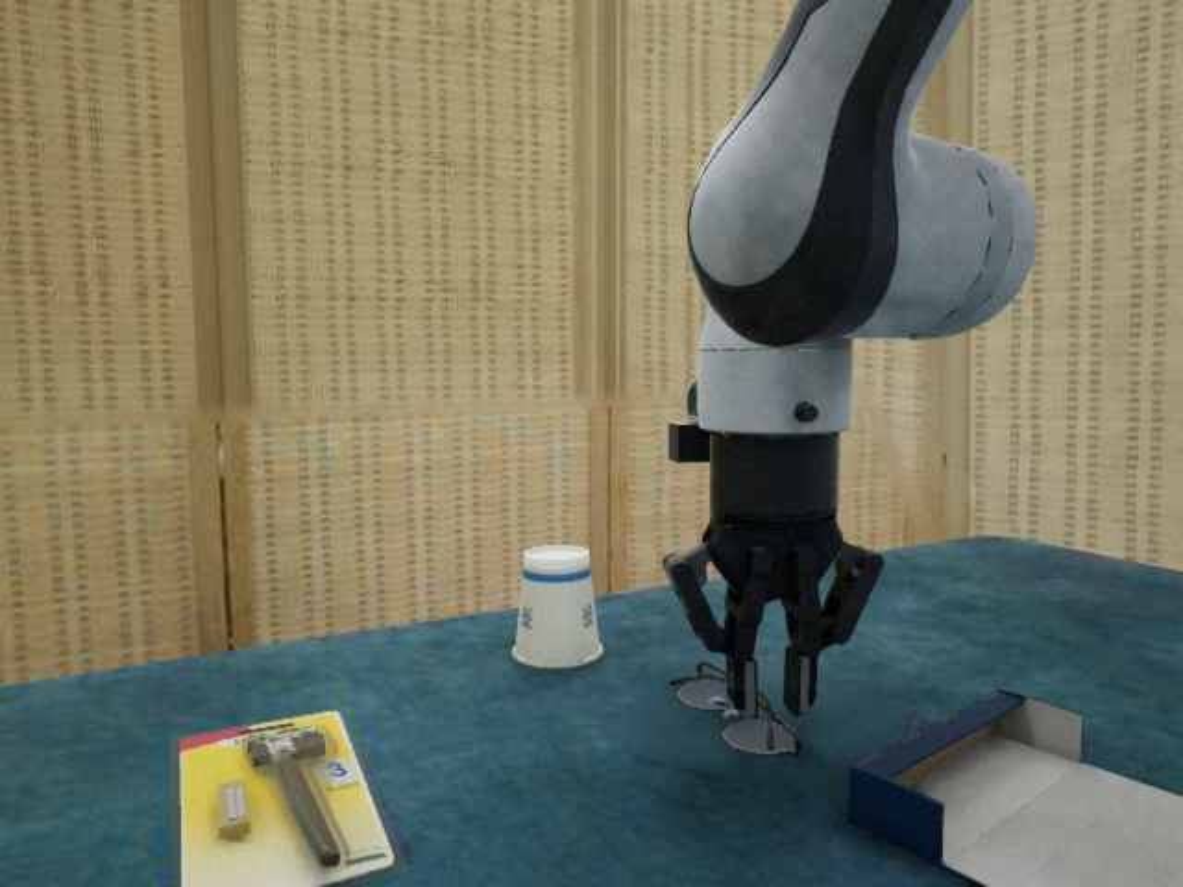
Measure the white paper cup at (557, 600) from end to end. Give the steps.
True size: about 10.2 cm
Edge pixels: (557, 545), (557, 668)
Apparent size = 668 - 545 = 123 px
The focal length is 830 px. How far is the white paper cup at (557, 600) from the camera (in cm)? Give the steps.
Distance from the camera = focal length * true size / apparent size = 830 * 10.2 / 123 = 68.8 cm
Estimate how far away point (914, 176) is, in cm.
32.6
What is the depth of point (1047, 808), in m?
0.424
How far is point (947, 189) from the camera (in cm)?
34.4
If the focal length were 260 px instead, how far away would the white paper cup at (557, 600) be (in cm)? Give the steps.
Distance from the camera = focal length * true size / apparent size = 260 * 10.2 / 123 = 21.6 cm
